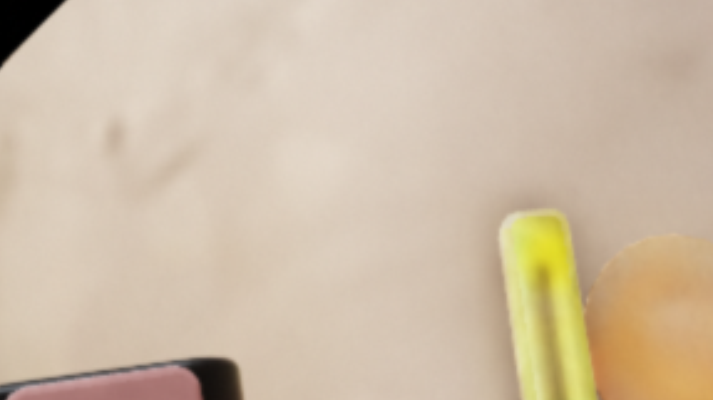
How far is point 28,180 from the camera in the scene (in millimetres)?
222

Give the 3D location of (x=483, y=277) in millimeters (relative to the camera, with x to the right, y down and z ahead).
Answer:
(29, 17, 211)

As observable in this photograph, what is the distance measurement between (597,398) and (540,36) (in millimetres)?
87

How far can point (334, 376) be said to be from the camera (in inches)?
8.13

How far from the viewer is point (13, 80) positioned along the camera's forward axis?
23.0cm

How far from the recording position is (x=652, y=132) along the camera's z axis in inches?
8.61

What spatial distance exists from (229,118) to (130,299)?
4.8 centimetres

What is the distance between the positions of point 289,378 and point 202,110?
6.7cm

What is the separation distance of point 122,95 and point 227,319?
0.196ft

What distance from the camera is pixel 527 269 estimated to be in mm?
201

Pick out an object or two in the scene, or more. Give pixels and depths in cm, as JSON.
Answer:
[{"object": "yellow utility knife", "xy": [547, 373], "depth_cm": 19.5}]

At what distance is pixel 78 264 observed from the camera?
0.710ft

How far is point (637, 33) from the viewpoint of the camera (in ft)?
0.741

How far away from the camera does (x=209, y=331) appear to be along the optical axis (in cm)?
21.1

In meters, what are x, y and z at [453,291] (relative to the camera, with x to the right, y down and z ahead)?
(0.022, 0.021, 0.210)
